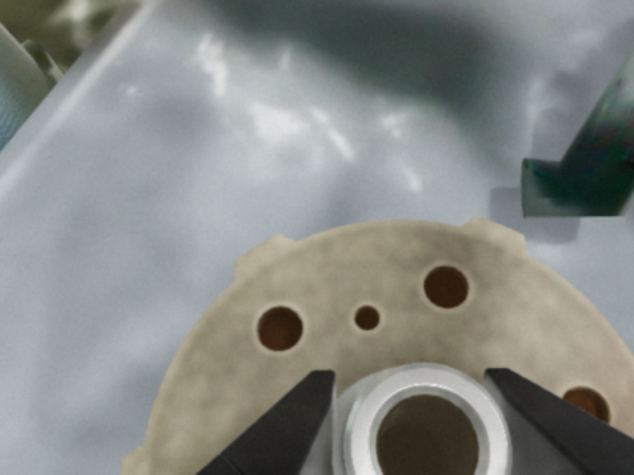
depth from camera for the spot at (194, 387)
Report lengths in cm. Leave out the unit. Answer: 11.8
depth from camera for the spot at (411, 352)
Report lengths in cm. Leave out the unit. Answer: 11.9
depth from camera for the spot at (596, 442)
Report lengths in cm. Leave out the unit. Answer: 7.3
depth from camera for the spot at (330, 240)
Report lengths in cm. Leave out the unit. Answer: 12.9
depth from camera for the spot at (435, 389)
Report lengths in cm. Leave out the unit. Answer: 8.4
